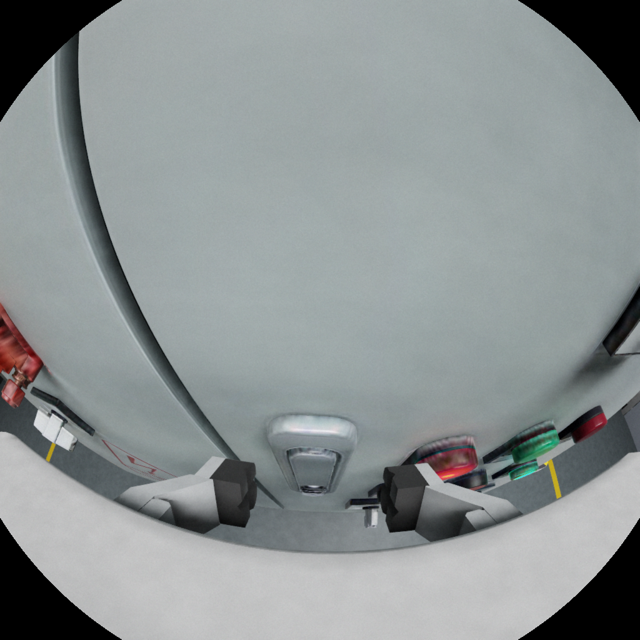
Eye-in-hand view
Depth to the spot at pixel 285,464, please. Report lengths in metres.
approx. 0.098 m
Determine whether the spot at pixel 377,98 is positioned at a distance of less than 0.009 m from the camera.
no
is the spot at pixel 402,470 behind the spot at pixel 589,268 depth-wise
yes
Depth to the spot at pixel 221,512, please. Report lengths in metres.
approx. 0.059 m
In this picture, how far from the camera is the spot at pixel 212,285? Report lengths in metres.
approx. 0.043 m
